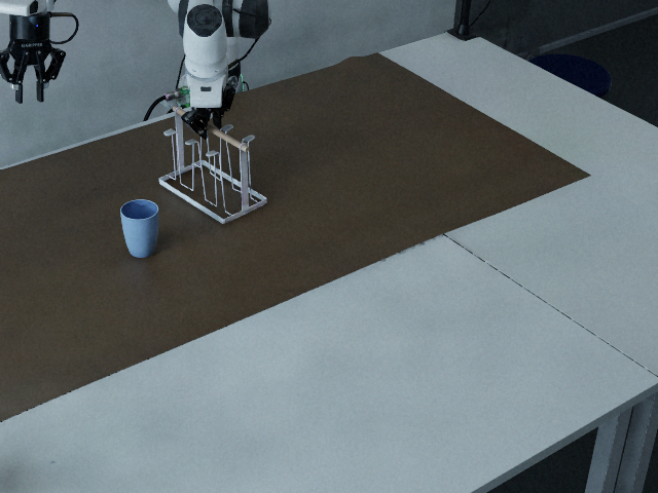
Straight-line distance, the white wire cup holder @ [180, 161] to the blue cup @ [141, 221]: 0.4 metres.
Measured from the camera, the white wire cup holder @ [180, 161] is 2.8 metres away.
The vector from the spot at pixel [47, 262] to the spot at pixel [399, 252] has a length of 0.7 metres.
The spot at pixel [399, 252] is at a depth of 2.6 metres.
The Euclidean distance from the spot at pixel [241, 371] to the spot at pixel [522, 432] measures 0.5 metres.
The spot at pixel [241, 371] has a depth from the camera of 2.3 metres.
